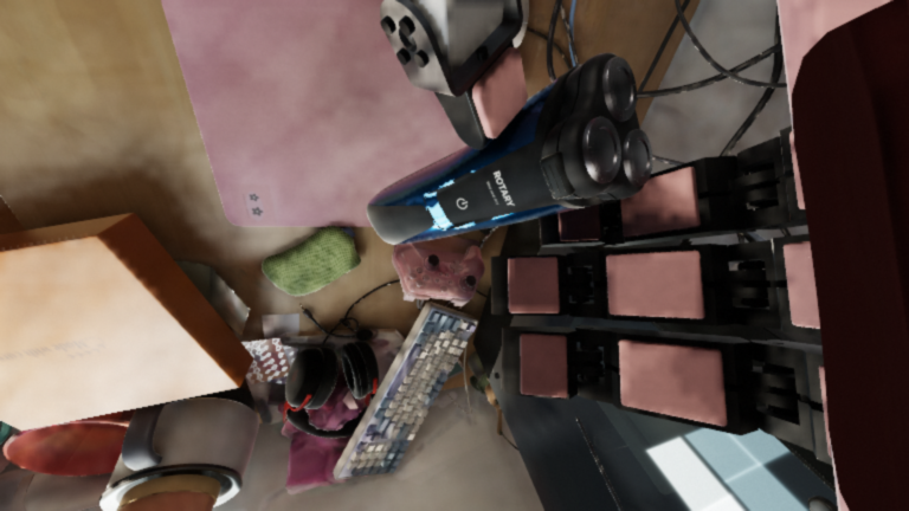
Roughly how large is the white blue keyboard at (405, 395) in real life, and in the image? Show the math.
True size ≈ 38.3 cm
Opposite edges: (361, 476), (453, 310)
Apparent size = √((453 - 361)² + (476 - 310)²) = 190 px
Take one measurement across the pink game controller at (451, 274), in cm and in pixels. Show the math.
True size ≈ 13.5 cm
Opposite edges: (397, 274), (482, 275)
Apparent size = √((482 - 397)² + (275 - 274)²) = 85 px
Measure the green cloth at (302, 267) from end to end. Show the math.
True size ≈ 13.7 cm
Opposite edges: (273, 283), (353, 242)
Apparent size = √((353 - 273)² + (283 - 242)²) = 90 px
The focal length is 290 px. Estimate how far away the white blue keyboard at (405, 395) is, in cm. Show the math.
Distance from the camera = focal length × true size / apparent size = 290 × 38.3 / 190 = 58.5 cm
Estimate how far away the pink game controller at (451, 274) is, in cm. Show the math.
Distance from the camera = focal length × true size / apparent size = 290 × 13.5 / 85 = 46.1 cm
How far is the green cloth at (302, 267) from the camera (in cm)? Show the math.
Distance from the camera = focal length × true size / apparent size = 290 × 13.7 / 90 = 44.1 cm
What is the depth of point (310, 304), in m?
0.505
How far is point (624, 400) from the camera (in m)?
0.108
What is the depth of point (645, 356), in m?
0.106
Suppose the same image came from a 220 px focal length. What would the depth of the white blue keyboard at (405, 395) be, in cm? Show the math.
Distance from the camera = focal length × true size / apparent size = 220 × 38.3 / 190 = 44.3 cm
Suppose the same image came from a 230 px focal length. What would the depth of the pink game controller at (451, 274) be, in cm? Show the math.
Distance from the camera = focal length × true size / apparent size = 230 × 13.5 / 85 = 36.5 cm
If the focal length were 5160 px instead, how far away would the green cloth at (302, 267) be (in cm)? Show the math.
Distance from the camera = focal length × true size / apparent size = 5160 × 13.7 / 90 = 785.5 cm
